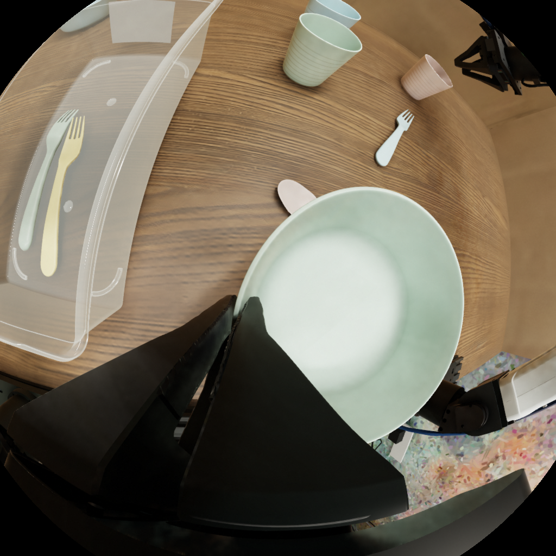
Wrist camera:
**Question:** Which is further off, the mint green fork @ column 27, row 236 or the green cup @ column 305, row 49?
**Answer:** The green cup

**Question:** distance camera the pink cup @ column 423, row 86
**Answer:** Roughly 24.3 cm

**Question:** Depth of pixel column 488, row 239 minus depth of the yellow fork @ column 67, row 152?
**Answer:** Roughly 25.2 cm

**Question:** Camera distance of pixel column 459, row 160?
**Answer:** Roughly 33.7 cm

